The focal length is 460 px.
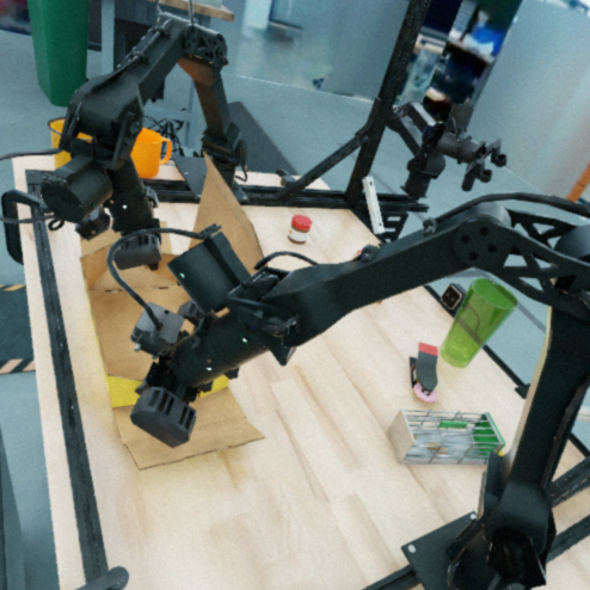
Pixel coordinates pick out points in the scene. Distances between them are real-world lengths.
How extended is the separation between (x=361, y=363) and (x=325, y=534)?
31.3cm

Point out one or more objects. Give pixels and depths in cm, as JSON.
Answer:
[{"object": "green clear cup", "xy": [481, 306], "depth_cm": 75.4}, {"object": "cage", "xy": [485, 426], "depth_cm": 68.6}]

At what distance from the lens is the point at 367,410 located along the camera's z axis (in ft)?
2.308

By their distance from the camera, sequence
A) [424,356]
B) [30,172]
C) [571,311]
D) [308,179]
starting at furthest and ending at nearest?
[308,179] > [30,172] > [424,356] > [571,311]

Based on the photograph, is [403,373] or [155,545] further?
[403,373]

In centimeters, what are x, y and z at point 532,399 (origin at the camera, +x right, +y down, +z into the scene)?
(19.7, 8.7, 36.7)

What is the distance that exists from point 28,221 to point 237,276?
1.031ft

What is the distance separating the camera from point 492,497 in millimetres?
412

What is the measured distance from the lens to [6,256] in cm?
203.7

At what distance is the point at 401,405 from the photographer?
0.730m

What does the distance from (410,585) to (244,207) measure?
0.865 m

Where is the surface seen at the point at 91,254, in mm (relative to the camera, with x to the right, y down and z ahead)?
(-304, -59, 725)

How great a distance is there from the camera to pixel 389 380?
77.0cm

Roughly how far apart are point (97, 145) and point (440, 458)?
644 millimetres

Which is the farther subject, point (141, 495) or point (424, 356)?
point (424, 356)

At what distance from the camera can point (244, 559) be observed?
0.489m

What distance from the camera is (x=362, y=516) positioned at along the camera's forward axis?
56.0 centimetres

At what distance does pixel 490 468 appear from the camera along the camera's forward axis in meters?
0.438
